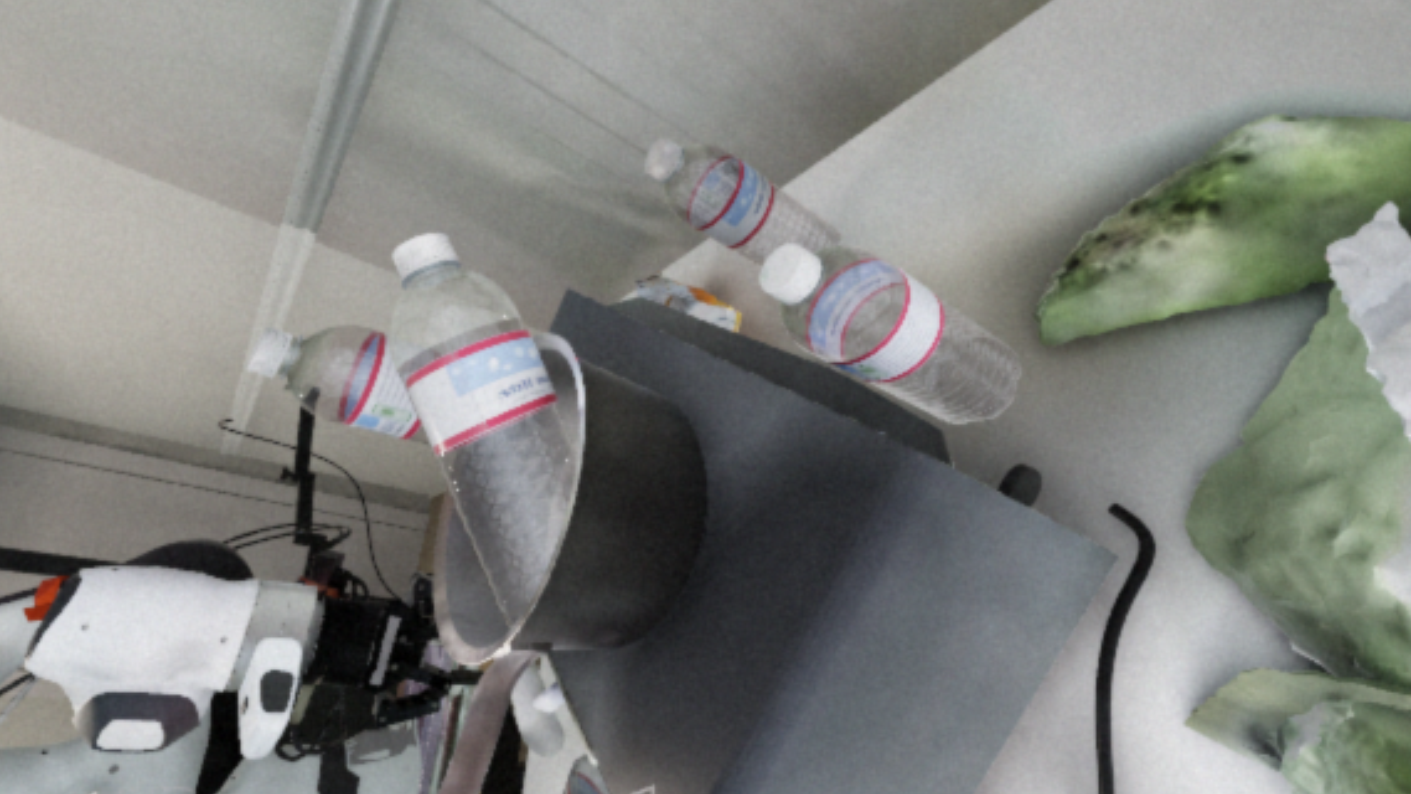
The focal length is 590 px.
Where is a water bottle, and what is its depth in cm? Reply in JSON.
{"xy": [953, 353], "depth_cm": 32.8}
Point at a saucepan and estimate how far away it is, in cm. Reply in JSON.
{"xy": [618, 522], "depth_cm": 23.1}
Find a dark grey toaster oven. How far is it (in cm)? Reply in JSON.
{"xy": [715, 743], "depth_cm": 22.9}
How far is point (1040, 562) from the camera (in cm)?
25.4
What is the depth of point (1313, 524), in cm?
23.1
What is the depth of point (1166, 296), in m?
0.306
